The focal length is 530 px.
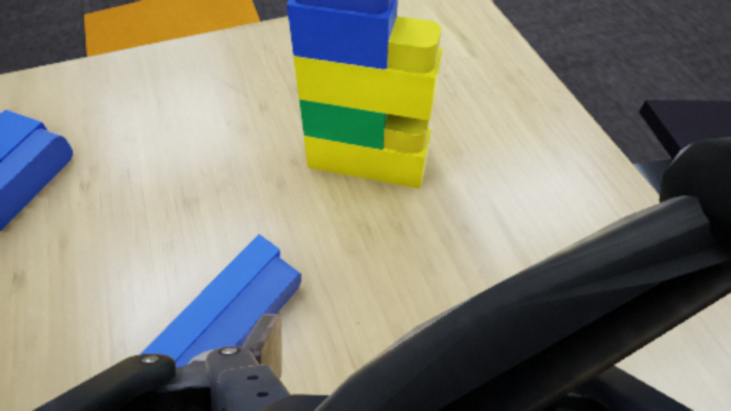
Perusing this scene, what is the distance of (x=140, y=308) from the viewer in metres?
0.37

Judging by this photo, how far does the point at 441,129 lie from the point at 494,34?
0.15 m

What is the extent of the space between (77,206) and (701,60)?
1.93 meters

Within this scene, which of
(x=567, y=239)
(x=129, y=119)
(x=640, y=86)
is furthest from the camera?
(x=640, y=86)

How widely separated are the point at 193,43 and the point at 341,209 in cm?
26.0

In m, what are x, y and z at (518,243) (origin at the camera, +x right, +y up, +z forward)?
(0.115, -0.028, 0.400)

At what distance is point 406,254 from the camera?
1.293 ft

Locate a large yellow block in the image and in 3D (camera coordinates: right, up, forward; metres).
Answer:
(404, 160), at (0.030, 0.034, 0.408)

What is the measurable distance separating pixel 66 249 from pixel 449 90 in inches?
13.68

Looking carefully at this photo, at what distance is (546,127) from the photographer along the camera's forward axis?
0.47 m

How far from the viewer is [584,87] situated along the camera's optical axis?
1.67 m

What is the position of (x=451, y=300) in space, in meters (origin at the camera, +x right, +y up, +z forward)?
(0.060, -0.066, 0.372)

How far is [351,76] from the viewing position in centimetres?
35.5

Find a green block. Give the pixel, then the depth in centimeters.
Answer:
(320,117), 39.3 centimeters

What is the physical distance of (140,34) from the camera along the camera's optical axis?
1.82m

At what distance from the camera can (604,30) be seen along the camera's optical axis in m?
1.84

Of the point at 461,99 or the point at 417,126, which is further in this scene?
the point at 461,99

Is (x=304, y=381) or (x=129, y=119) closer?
(x=304, y=381)

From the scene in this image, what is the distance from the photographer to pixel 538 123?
0.48m
